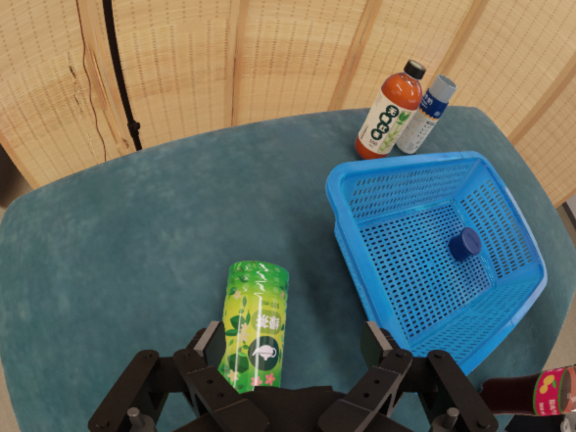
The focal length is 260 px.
1. What's the depth of the soda bottle at pixel (500, 389) in this frame? [centimetres] Answer in JSON.
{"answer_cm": 21.9}
2. Depth-wise, the tea bottle at pixel (398, 92) or the point at (8, 147): which comes first? Answer in JSON.
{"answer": "tea bottle at pixel (398, 92)"}
3. From this vantage point, how far off is the blue basket at pixel (499, 300)? [centimetres] Answer in JSON.
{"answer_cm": 29.2}
4. Which of the two, the point at (331, 99) or the point at (54, 376), is further from the camera? Answer in JSON.
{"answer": "point at (331, 99)"}
